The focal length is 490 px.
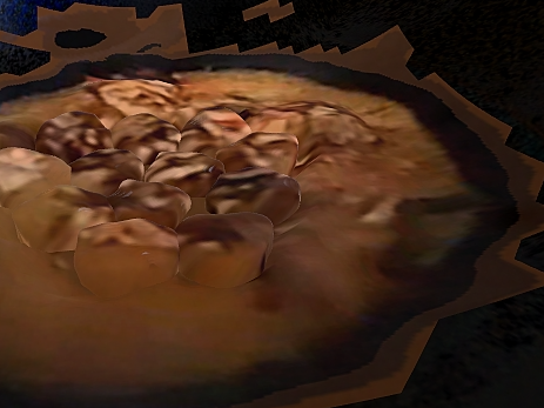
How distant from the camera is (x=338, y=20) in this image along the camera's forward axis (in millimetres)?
266

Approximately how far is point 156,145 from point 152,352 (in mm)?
105

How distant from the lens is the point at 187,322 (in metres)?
0.12

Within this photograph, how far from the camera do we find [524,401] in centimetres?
8.5

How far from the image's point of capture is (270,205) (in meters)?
0.16

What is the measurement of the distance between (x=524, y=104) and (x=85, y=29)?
211 mm

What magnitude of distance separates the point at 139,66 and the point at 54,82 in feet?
0.15

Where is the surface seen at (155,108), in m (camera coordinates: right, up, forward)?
(-0.055, 0.044, 0.225)

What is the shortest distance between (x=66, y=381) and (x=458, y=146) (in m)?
0.15

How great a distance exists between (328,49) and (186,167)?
0.384ft

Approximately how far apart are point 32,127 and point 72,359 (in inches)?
5.32

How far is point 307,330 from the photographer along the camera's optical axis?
0.12 m

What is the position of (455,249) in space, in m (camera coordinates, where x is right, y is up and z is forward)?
(0.049, -0.013, 0.143)

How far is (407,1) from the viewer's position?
256mm

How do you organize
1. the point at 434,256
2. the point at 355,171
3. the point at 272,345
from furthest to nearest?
the point at 355,171 → the point at 434,256 → the point at 272,345

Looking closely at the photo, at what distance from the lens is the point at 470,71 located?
21.9 cm

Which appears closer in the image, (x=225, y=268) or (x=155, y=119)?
(x=225, y=268)

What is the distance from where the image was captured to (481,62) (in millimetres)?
219

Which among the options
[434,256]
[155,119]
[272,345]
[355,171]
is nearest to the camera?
[272,345]

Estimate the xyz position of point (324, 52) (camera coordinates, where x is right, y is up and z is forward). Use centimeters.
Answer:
(2.5, 7.7, 25.7)

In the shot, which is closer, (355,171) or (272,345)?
(272,345)

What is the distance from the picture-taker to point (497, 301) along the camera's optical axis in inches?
4.63
